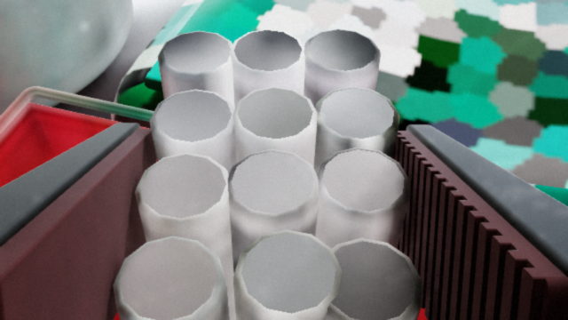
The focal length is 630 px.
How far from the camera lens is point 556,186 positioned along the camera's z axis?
16.3 cm

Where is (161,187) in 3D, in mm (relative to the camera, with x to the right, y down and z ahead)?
(-19, 4, 101)

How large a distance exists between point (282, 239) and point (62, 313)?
3.5 cm

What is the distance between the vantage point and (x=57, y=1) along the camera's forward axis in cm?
23.8

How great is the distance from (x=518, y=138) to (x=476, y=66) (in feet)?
0.11

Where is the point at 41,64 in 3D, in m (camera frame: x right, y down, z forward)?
(-0.095, -0.037, 0.247)

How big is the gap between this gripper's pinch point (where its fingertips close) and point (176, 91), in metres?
0.03

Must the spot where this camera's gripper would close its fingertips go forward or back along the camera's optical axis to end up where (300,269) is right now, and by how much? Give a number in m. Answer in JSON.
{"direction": "back", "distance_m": 0.033}

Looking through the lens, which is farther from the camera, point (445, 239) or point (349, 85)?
point (349, 85)

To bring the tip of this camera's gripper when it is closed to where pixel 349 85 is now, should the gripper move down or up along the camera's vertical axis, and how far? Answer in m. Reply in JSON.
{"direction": "up", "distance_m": 0.019}

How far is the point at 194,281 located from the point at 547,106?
0.14 m

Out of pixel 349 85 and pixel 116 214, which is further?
pixel 349 85

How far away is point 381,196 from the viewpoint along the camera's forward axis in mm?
100

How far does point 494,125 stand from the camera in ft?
0.60

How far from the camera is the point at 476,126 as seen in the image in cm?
18.3

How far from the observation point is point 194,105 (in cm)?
11.5

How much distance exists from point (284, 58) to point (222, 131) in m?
0.02

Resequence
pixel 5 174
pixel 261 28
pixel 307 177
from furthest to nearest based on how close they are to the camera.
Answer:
pixel 261 28 → pixel 5 174 → pixel 307 177

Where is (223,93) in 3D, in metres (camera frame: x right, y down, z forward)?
(-0.012, -0.013, 0.126)

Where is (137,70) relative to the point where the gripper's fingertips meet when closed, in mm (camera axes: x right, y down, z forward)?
(-44, -33, 77)

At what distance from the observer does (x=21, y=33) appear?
234mm

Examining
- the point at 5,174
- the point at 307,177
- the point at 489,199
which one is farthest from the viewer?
the point at 5,174

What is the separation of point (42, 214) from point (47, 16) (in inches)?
7.46

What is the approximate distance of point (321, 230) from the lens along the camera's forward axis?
105 mm

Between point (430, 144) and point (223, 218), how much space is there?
0.118 feet

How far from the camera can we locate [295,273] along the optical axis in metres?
0.09
